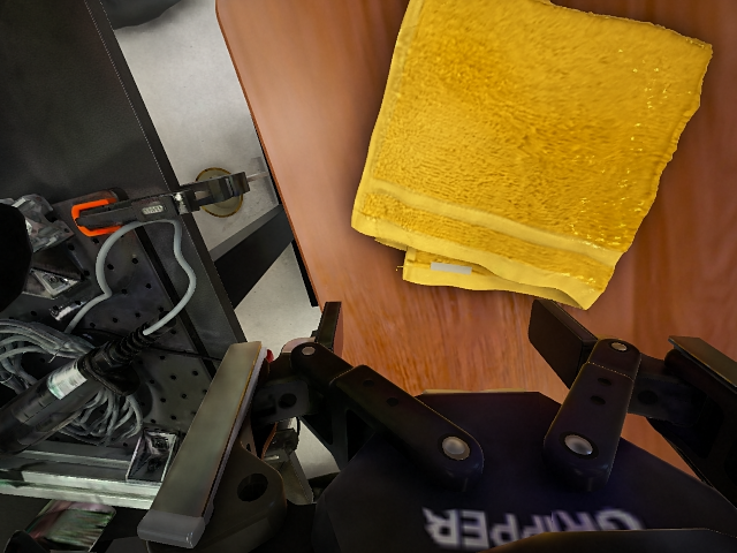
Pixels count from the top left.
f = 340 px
Q: Compute the depth of the grey cable seen at (70, 341) in camera coordinates. Measure in cm.
A: The grey cable seen at (70, 341) sits about 31.7 cm away.
Q: Which of these two is further from the camera: the black cylinder seen at (60, 408), the yellow towel seen at (525, 183)?
A: The black cylinder is the more distant one.
Q: What depth would a depth sensor at the camera report for the spot at pixel (417, 477)? Measure in cm.
A: Approximately 7.0 cm.
Q: When you look at this picture and think about how far things are from the camera, which would you say is nearer, the spot at pixel (507, 192) or the spot at pixel (484, 322)?
A: The spot at pixel (507, 192) is closer to the camera.
Q: From where the camera stands, is the spot at pixel (494, 242) or the spot at pixel (425, 548) closer?
A: The spot at pixel (425, 548), I think.
Q: Measure the straight-line distance from the grey cable seen at (70, 341) to the black cylinder seen at (60, 408). Measure in cm.
A: Straight line: 6.8 cm.
Q: distance camera the spot at pixel (610, 486)
Measure in cm.
A: The depth is 6.7 cm.
Q: What distance separates the spot at pixel (297, 544) from the camera? Measure in cm.
A: It's 6.4 cm away.
